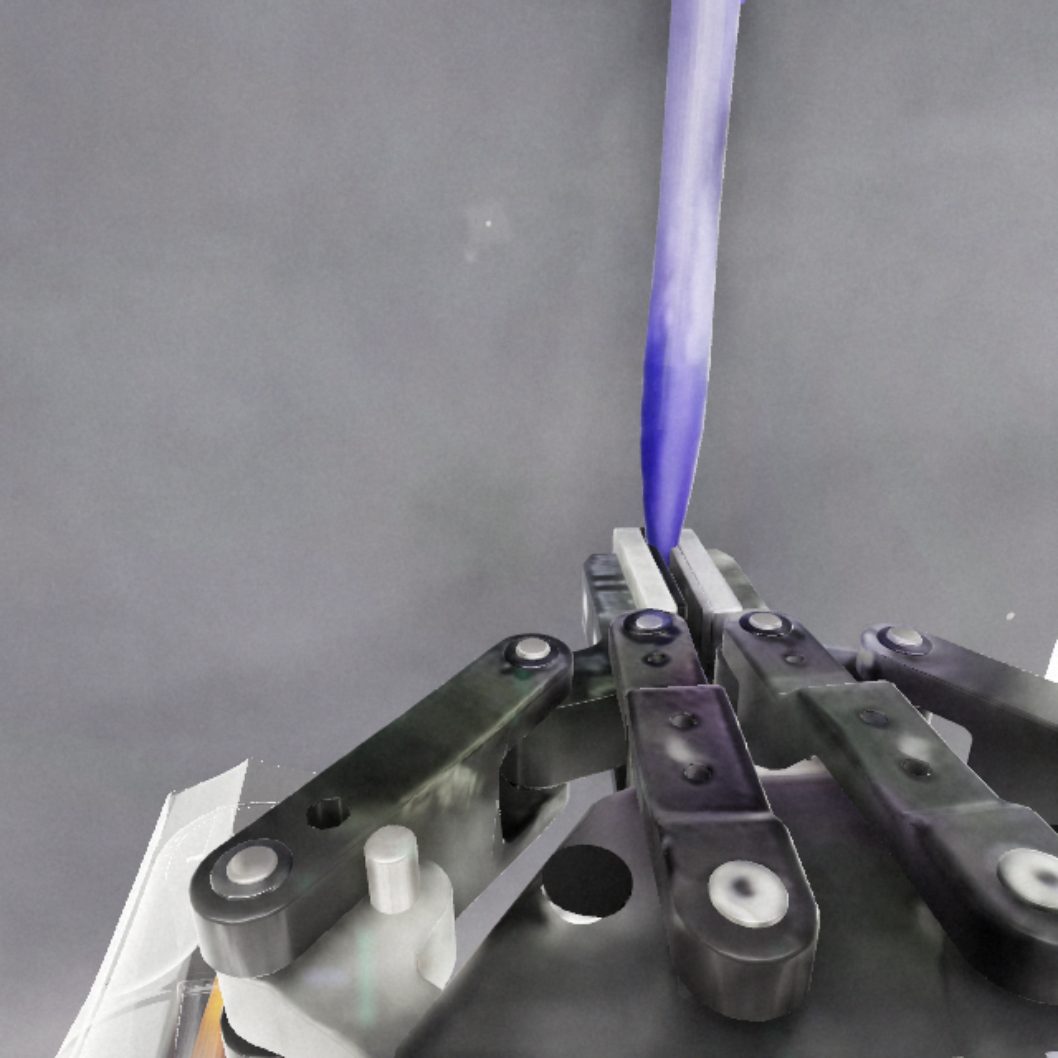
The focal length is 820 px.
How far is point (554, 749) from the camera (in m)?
0.115
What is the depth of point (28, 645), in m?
0.186
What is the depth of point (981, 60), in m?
0.161
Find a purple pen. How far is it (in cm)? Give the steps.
Position in the image: (683, 141)
Endpoints: (653, 277), (713, 283)
Apparent size = sqrt((713 - 653)^2 + (283 - 277)^2) = 60 px
Real size ≈ 1.0 cm
Distance = focal length * real size / apparent size = 820 * 1.0 / 60 = 13.7 cm
